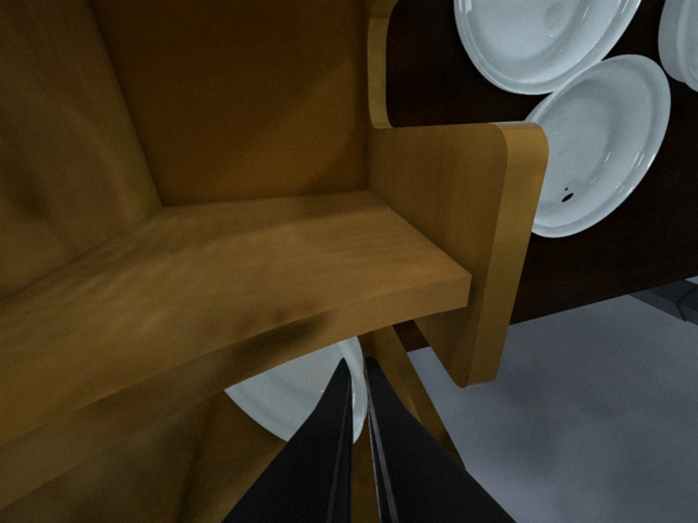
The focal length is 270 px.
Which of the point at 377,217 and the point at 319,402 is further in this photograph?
the point at 377,217

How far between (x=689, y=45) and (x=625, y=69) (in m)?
0.065

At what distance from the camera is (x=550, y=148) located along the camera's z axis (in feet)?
0.513

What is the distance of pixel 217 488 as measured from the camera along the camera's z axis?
0.119 metres

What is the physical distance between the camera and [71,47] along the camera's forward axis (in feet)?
0.288

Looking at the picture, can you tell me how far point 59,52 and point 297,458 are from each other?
0.429ft

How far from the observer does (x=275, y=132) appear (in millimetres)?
127

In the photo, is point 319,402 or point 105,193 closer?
point 319,402

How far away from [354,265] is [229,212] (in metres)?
0.075

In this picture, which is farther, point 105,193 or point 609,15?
point 609,15

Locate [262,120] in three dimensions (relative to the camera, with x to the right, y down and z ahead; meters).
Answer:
(-0.039, -0.064, 0.124)

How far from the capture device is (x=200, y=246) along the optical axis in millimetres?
82

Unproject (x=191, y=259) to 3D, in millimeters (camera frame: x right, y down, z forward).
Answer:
(-42, -1, 74)

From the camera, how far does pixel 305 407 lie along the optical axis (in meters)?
0.133

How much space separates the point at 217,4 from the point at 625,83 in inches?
7.71

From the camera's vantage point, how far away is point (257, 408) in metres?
0.138

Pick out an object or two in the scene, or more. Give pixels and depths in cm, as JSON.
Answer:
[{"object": "white cup lid", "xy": [625, 100], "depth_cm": 14.9}]

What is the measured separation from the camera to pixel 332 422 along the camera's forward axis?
0.206ft
